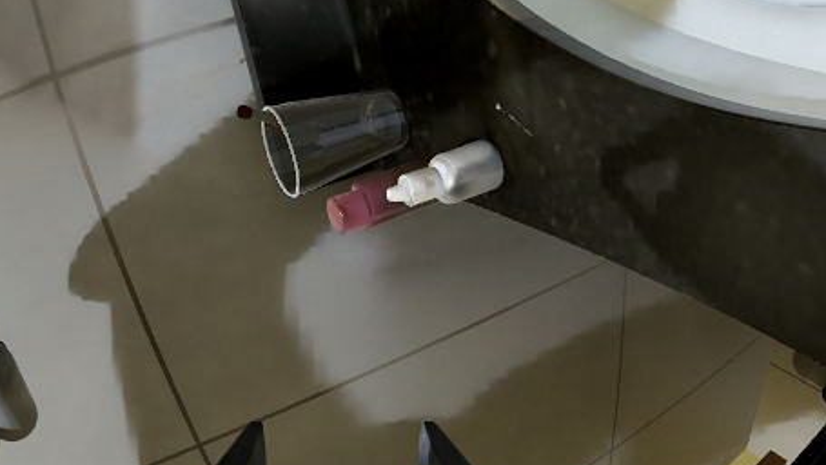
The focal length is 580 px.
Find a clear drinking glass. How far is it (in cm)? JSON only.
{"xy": [327, 155], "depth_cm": 37.6}
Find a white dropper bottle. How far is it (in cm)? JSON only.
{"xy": [480, 173], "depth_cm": 31.2}
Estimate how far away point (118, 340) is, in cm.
46.2
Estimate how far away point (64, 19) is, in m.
0.351
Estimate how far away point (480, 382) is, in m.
0.649
